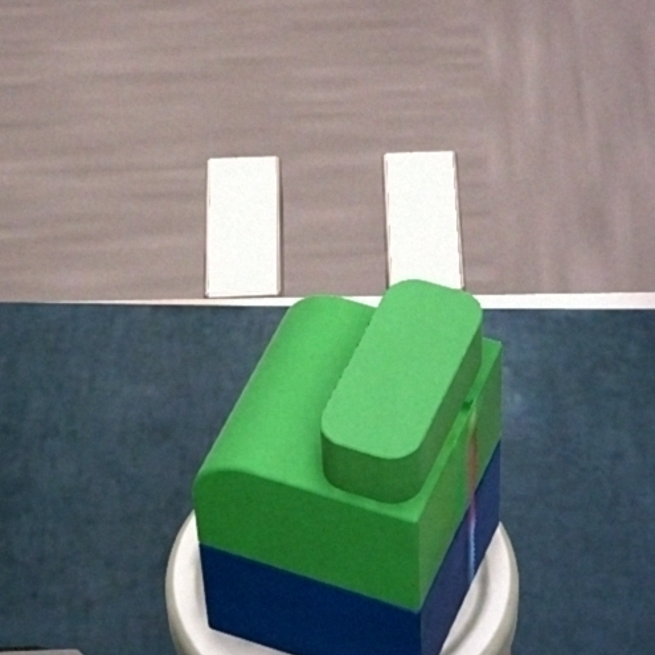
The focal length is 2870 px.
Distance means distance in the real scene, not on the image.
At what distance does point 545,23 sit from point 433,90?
11.4 centimetres

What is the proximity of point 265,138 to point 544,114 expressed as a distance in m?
0.210

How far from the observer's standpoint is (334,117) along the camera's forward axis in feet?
7.061

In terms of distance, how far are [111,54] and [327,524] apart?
5.013 feet

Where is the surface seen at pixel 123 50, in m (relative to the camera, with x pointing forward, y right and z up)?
(2.206, -0.157, 0.213)

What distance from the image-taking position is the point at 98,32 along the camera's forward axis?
2220 mm

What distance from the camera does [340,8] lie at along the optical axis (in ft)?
7.318

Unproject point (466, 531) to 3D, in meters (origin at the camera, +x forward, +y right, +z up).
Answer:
(0.746, 0.036, -0.053)

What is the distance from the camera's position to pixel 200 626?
766mm

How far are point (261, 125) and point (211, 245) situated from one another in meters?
1.048

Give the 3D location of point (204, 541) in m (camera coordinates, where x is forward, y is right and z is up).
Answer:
(0.734, -0.031, -0.055)

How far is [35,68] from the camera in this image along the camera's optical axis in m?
2.196

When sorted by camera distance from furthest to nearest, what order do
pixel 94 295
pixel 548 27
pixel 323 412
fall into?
pixel 548 27
pixel 94 295
pixel 323 412

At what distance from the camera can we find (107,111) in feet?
7.095

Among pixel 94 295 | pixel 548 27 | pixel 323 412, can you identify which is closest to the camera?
pixel 323 412

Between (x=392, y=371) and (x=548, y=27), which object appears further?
(x=548, y=27)

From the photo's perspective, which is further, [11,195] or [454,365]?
[11,195]

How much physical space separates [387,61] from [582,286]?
0.270 metres

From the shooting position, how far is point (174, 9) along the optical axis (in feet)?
7.331

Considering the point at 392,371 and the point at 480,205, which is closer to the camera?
the point at 392,371

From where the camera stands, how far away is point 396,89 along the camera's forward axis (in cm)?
217.0

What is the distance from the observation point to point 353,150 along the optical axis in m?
2.129

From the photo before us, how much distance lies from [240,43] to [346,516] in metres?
1.532
